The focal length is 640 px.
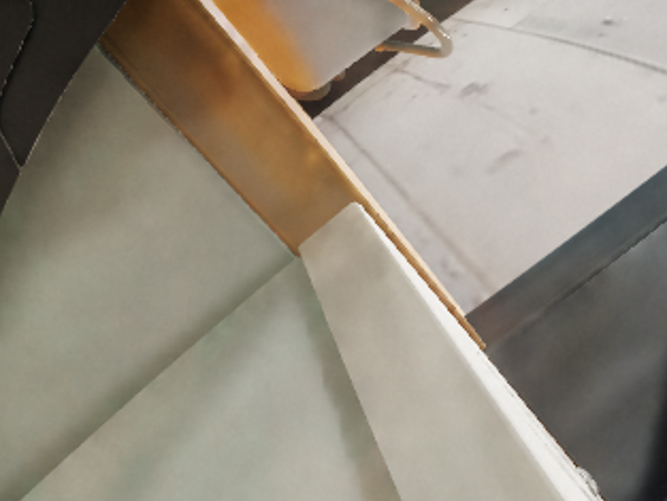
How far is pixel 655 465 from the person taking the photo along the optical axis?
0.126m

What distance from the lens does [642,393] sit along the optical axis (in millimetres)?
113

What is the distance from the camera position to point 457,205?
9.16 inches

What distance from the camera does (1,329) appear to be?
0.269 feet

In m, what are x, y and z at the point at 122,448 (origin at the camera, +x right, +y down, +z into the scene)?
(-0.029, 0.027, 0.081)

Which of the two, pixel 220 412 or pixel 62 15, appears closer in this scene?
pixel 62 15

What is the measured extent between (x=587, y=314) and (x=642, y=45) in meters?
0.182

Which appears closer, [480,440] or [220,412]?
[480,440]

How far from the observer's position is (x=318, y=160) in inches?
3.19

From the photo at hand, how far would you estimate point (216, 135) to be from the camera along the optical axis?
7.7 centimetres

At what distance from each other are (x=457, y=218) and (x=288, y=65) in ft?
0.281

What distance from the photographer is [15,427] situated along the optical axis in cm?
8.9

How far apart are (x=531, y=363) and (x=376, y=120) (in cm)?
26.1

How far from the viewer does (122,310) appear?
8.5 cm

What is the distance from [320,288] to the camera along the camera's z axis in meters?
0.073

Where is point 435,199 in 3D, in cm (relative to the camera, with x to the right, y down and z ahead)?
(4.0, -2.0, 24.6)

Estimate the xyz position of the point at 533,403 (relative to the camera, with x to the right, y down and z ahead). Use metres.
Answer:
(0.035, 0.027, 0.107)

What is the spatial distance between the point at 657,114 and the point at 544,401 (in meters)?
0.137

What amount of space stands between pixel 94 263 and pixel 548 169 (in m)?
0.172

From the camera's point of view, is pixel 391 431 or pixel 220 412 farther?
pixel 220 412

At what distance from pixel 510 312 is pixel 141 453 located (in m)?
0.062
